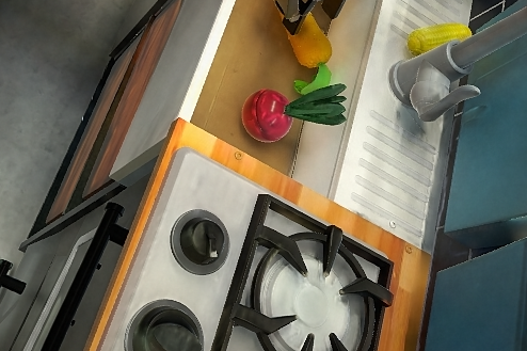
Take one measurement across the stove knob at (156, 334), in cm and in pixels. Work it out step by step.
Physical size ≈ 4.7 cm
Opposite edges: (133, 334), (199, 334)
Size in pixels = 199 - 133 = 66 px
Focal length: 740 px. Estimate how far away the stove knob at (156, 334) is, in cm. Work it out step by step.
Distance = focal length · physical size / size in pixels = 740 · 4.7 / 66 = 52.7 cm
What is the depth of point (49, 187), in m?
1.122
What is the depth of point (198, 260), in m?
0.553
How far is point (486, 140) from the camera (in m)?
0.651
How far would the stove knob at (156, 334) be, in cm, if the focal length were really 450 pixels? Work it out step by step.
Distance = focal length · physical size / size in pixels = 450 · 4.7 / 66 = 32.0 cm
